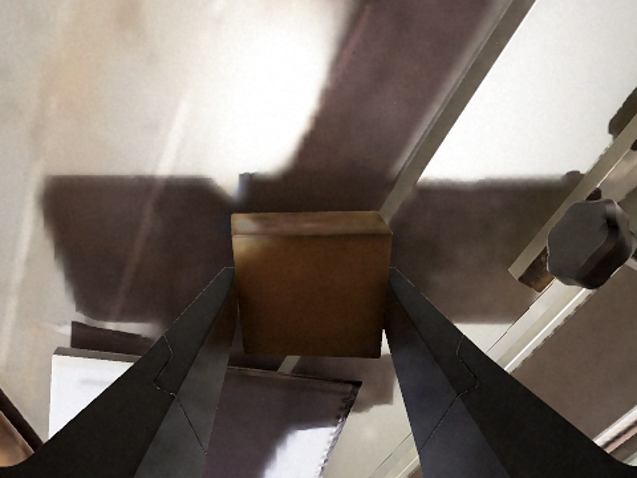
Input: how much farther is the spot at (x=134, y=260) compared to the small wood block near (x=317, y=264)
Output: 4 centimeters
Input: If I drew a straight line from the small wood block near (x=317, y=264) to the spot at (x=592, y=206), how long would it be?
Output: 9 centimeters
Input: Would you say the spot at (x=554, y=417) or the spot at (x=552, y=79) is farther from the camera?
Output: the spot at (x=552, y=79)
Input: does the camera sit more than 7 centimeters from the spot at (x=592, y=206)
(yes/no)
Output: yes
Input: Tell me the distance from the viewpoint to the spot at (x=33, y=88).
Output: 13 centimeters
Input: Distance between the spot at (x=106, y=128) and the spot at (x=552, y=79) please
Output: 15 centimeters
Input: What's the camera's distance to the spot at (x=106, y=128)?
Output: 13 centimeters
